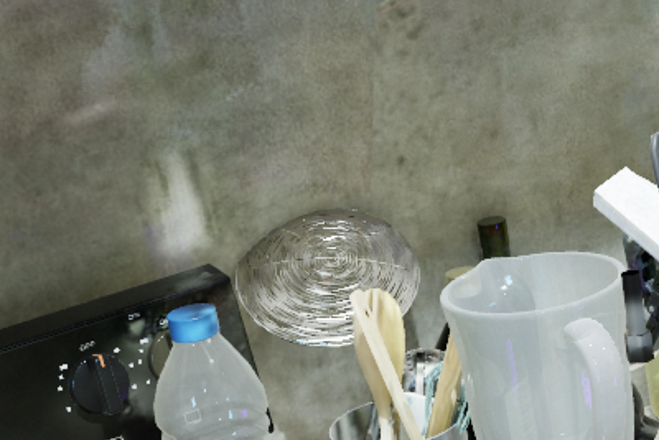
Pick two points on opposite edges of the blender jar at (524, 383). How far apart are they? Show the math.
Physical size ≈ 12.9 cm
Endpoints: (464, 387), (630, 377)
Size in the image = √((630 − 464)² + (387 − 377)²) = 166 px
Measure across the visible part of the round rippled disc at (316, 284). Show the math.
Physical size ≈ 16.6 cm
Endpoints: (254, 320), (403, 235)
Size in the image = √((403 − 254)² + (320 − 235)²) = 172 px
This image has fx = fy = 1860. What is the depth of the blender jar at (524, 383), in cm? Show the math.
Distance = focal length × physical size ÷ size in the image = 1860 × 12.9 ÷ 166 = 144.5 cm
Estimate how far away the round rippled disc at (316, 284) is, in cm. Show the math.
Distance = focal length × physical size ÷ size in the image = 1860 × 16.6 ÷ 172 = 179.5 cm
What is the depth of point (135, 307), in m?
1.571
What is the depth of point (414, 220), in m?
1.842
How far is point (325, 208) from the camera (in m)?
1.784
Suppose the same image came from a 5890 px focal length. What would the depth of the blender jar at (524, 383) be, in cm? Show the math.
Distance = focal length × physical size ÷ size in the image = 5890 × 12.9 ÷ 166 = 457.7 cm
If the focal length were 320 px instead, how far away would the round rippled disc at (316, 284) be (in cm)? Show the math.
Distance = focal length × physical size ÷ size in the image = 320 × 16.6 ÷ 172 = 30.9 cm
